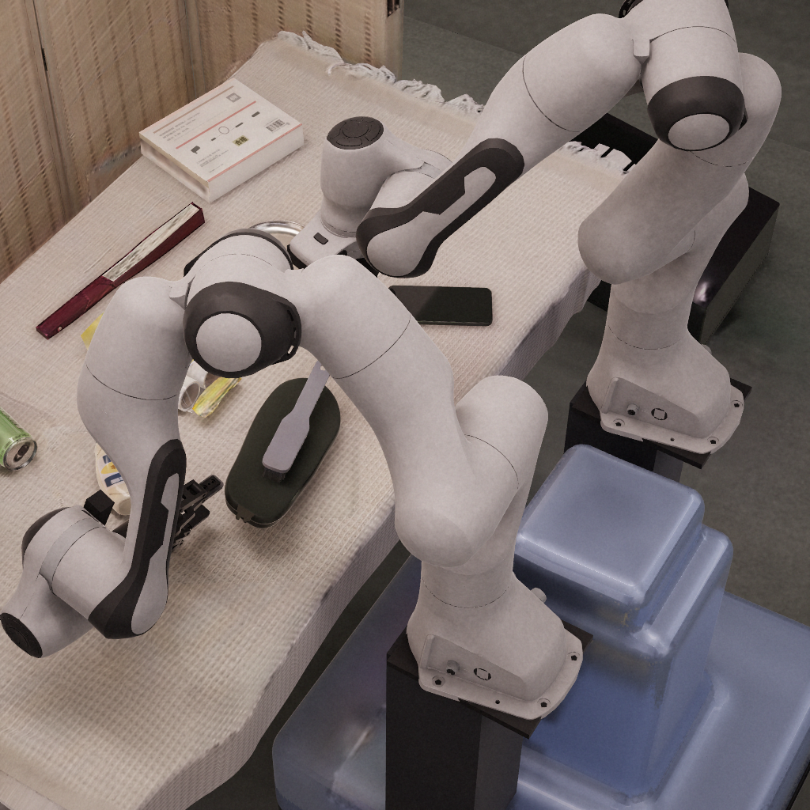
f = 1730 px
For the white box, the width is 0.21 m.
The distance between the lens and the grey brush is 2.30 m.
Taking depth into account, the white box at pixel (191, 141) and the grey brush at pixel (292, 440) are 0.69 m apart.
The camera is separated from the white box by 2.77 m.
